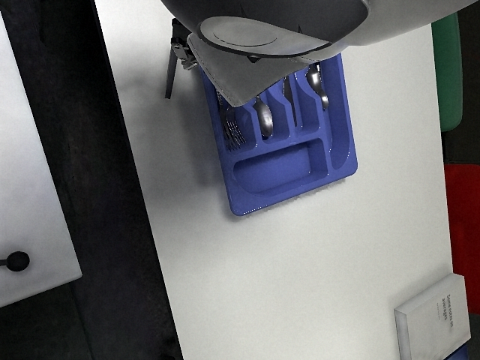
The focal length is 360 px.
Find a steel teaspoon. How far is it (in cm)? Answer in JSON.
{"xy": [312, 73], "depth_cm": 67.1}
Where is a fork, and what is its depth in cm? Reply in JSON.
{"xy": [229, 117], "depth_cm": 59.1}
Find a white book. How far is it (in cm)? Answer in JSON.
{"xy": [430, 331], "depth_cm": 86.7}
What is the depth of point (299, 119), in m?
0.670
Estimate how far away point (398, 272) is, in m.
0.845
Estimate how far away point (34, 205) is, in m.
0.449
